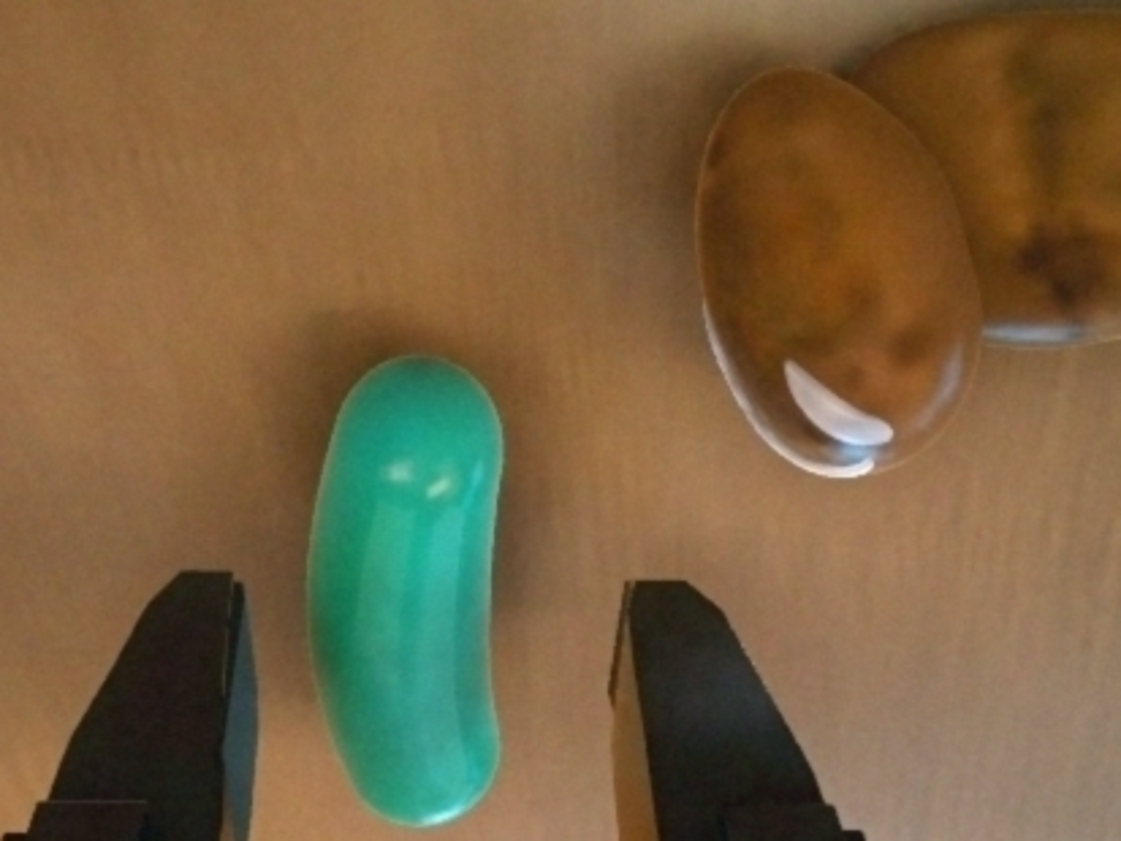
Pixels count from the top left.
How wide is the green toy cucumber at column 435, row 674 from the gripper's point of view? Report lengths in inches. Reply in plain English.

The green toy cucumber at column 435, row 674 is roughly 0.9 in across.

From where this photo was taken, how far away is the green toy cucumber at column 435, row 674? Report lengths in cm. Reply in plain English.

The green toy cucumber at column 435, row 674 has a depth from the camera of 14.5 cm.

